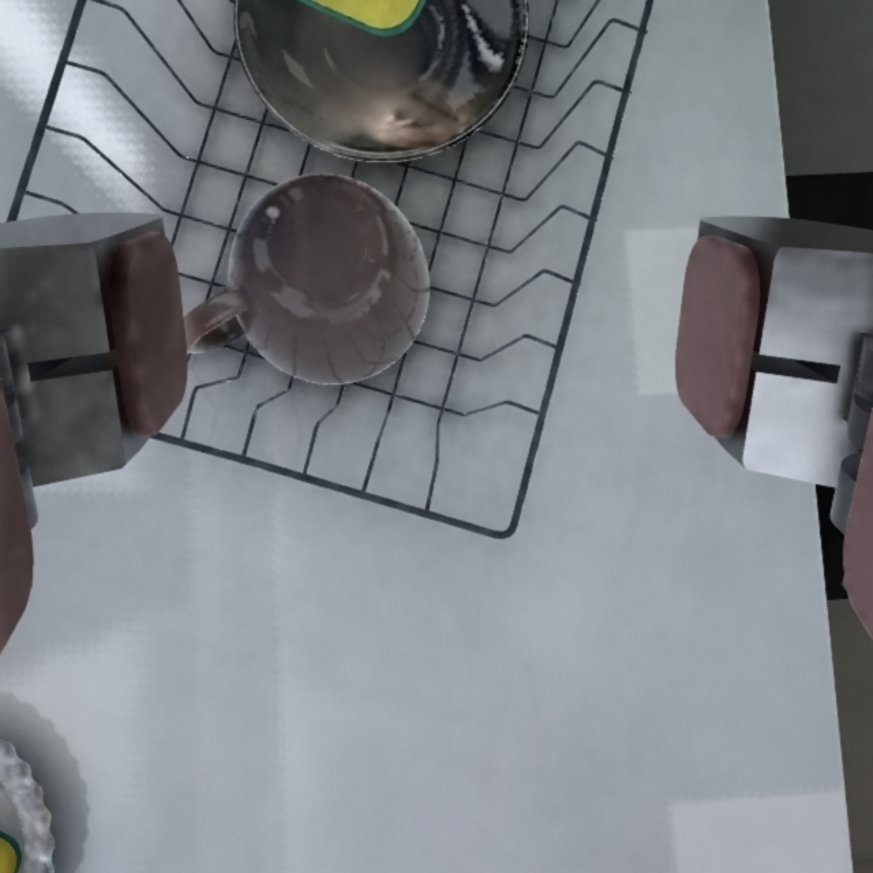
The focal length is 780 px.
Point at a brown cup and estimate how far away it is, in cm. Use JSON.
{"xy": [343, 284], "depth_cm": 35.1}
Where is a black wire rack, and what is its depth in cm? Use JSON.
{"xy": [645, 19], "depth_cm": 36.7}
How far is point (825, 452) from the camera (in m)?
0.111
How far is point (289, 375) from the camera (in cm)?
42.8
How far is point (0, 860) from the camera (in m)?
0.376
